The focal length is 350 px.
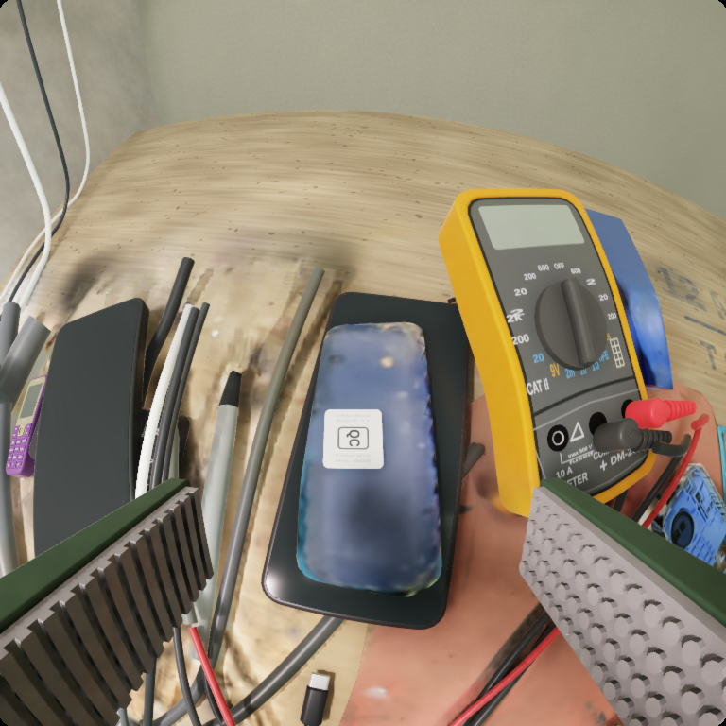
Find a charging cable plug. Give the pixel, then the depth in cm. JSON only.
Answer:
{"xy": [319, 682], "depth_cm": 10.2}

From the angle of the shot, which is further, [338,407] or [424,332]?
[424,332]

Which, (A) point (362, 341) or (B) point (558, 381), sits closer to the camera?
(B) point (558, 381)

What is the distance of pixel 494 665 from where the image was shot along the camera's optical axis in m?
0.105

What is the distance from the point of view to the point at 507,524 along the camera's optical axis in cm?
14.0

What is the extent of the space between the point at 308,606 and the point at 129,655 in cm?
10.1

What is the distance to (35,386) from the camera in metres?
0.163

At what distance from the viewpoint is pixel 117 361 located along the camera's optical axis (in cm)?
16.0

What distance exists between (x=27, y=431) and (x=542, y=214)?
0.316 m

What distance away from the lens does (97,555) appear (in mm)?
33

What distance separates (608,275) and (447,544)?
14.1 cm

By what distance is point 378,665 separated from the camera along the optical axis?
10.9 cm

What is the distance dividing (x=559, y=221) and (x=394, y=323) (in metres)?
0.099

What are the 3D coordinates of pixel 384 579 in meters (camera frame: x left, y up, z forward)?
(-0.008, -0.081, 0.114)

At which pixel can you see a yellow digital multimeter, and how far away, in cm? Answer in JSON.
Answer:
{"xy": [508, 256], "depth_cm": 13.1}

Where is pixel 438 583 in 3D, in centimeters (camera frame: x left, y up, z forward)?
(-3.0, -8.8, 11.8)

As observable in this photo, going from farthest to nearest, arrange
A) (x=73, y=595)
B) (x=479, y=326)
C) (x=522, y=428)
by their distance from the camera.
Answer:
(x=479, y=326), (x=522, y=428), (x=73, y=595)

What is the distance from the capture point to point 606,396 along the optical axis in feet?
0.399

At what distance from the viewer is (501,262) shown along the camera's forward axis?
131mm

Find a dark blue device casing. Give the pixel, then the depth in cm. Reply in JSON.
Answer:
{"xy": [377, 539], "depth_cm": 12.2}
